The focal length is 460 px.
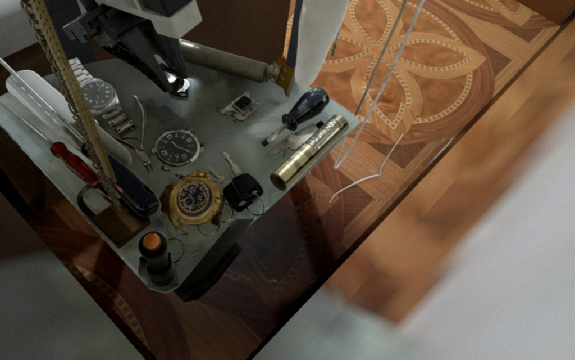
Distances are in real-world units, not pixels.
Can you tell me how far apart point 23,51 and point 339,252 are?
0.850m

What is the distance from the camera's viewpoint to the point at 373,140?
1.443m

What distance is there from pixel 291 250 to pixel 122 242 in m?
0.823

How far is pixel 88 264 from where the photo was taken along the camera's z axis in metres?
1.125

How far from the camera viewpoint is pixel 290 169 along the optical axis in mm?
448

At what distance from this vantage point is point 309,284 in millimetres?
1163

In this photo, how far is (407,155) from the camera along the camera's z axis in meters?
1.427

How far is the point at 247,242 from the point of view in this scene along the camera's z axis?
1.206 m

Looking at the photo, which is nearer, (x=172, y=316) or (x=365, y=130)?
(x=172, y=316)

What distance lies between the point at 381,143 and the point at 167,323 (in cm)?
81.6

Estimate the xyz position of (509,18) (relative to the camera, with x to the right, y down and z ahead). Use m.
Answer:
(0.906, -0.659, 1.878)

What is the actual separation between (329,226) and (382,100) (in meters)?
0.527

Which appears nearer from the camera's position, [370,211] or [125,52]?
[125,52]

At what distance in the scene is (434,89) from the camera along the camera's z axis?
1.599 m

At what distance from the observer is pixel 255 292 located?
3.724 ft

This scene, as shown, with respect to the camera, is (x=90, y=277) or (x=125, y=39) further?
(x=90, y=277)

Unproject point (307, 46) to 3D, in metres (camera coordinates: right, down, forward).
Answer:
(0.014, -0.094, 0.325)
